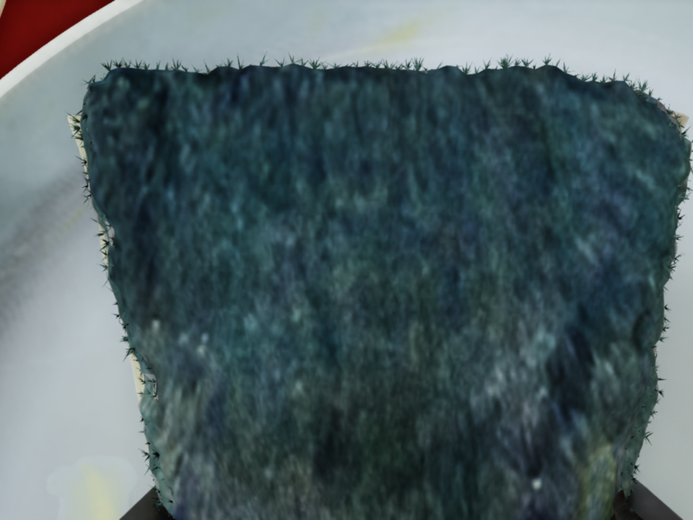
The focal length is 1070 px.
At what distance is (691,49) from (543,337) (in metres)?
0.082

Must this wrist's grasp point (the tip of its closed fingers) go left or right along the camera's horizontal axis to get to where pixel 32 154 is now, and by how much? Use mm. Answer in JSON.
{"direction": "left", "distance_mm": 47}

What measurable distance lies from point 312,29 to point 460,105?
0.233 ft

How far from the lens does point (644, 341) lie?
3.34 inches

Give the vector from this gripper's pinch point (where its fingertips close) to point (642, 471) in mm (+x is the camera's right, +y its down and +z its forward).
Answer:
(36, 5, 47)

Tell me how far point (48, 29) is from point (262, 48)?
34 millimetres

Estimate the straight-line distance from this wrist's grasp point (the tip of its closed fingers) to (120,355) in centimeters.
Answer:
6.3

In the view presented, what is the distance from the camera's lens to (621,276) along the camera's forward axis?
84mm

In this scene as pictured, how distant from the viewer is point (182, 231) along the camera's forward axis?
0.085 m

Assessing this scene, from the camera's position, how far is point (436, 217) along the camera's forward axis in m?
0.085

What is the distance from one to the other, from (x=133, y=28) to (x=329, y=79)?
6.3cm

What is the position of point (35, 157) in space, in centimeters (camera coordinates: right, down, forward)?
(-4.2, -1.4, 14.5)

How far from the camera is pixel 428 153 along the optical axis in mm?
85

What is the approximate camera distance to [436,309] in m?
0.085

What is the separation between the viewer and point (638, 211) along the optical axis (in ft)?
0.275

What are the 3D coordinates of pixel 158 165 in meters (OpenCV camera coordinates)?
(-0.015, -0.007, 0.084)

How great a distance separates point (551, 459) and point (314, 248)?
0.082 ft

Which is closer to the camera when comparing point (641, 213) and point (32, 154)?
point (641, 213)

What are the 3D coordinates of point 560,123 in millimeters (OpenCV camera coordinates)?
(17, -11, 85)

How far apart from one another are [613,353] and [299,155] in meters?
0.030

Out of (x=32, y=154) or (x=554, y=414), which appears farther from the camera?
(x=32, y=154)

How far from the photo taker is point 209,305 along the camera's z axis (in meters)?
0.085

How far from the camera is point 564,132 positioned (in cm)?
8.5
